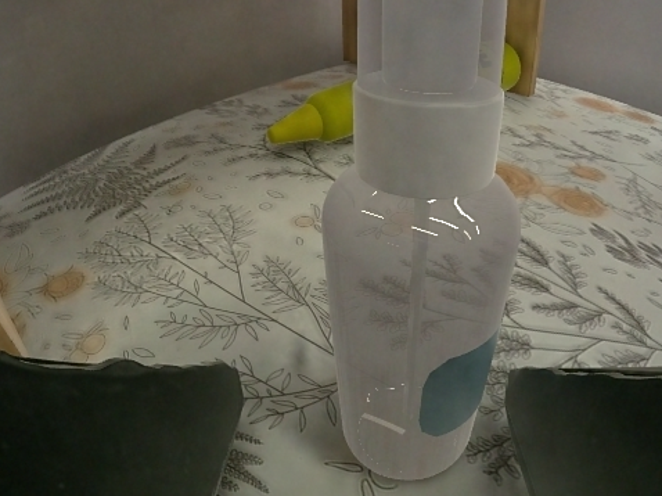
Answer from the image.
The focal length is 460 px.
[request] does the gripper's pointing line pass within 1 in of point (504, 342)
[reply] No.
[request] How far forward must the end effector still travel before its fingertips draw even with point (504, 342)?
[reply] 1.1 in.
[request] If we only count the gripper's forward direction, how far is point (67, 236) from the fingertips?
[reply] 3.5 in.
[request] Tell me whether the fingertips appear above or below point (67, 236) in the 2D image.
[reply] Below.
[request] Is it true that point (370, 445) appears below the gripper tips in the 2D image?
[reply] Yes.
